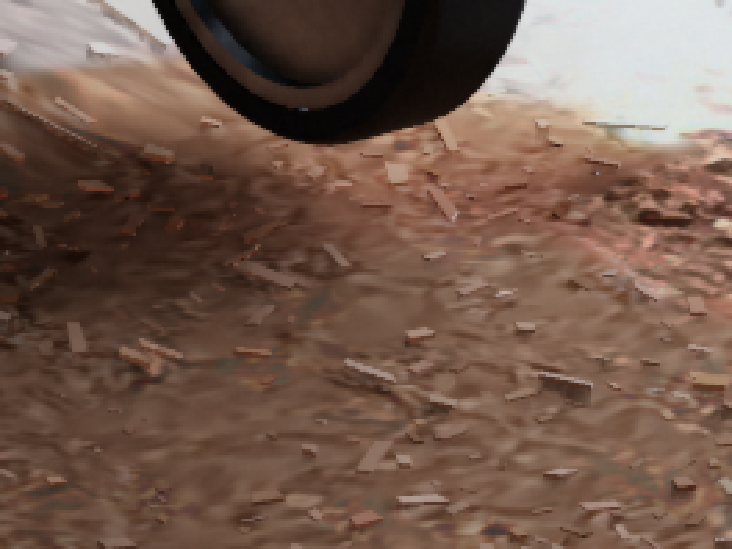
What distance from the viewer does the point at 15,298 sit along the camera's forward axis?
8.037ft

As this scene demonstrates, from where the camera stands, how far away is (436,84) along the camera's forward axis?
2.472m

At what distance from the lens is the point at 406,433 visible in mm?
2392

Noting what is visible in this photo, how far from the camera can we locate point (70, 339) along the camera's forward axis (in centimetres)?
242.6

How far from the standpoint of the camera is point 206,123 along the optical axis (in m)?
2.587
